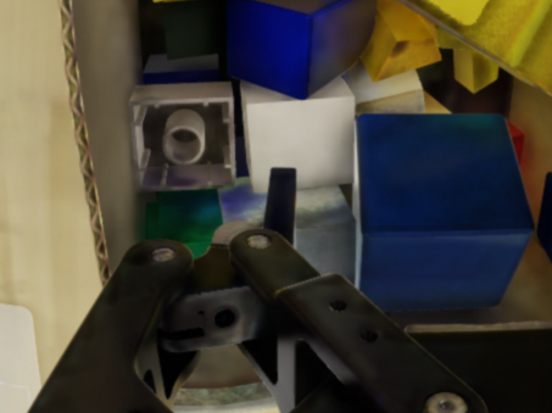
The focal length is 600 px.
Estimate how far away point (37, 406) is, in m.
0.073
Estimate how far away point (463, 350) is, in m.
0.091
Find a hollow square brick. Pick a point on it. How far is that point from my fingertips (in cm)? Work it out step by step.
Where the fingertips would meet: at (420, 188), depth: about 17.2 cm
Hollow square brick: at (189, 128), depth: about 18.2 cm
Forward = object depth - fingertip depth = 18.2 - 17.2 = 1.0 cm
Right of the fingertips: about -6.9 cm
Down from the fingertips: about -1.7 cm
Total distance = sqrt(forward^2 + right^2 + down^2) = sqrt(1.0^2 + (-6.9)^2 + (-1.7)^2) = 7.2 cm
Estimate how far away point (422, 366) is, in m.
0.079
